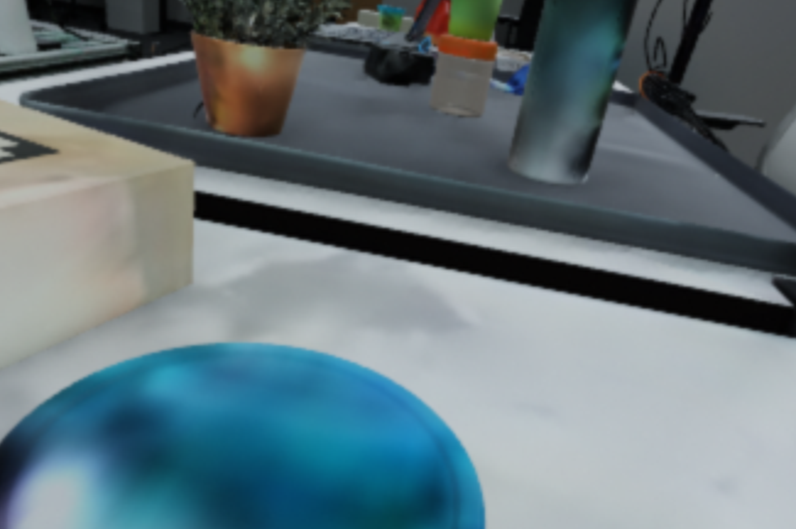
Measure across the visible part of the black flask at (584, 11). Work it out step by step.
True size ≈ 7.0 cm
Edges: (543, 1), (631, 23)
Size in the image = √((631 - 543)² + (23 - 1)²) = 91 px
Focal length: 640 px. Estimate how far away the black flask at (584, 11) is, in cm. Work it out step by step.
Distance = focal length × true size / size in the image = 640 × 7.0 / 91 = 49.2 cm
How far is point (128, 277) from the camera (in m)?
0.27
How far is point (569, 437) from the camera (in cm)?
24.6
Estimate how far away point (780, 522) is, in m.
0.22
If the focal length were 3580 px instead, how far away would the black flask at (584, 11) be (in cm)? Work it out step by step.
Distance = focal length × true size / size in the image = 3580 × 7.0 / 91 = 275.4 cm
